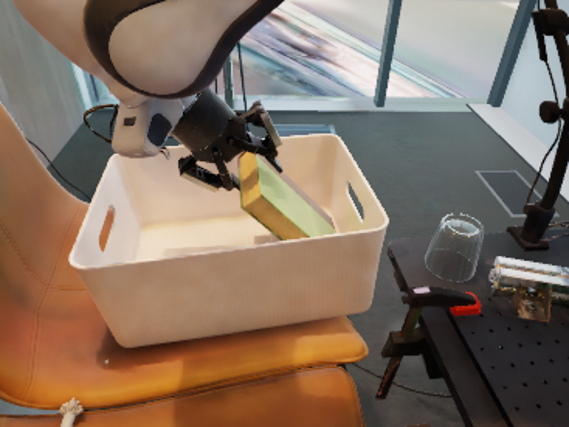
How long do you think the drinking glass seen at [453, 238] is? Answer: The actual length of the drinking glass seen at [453, 238] is close to 10.1 cm.
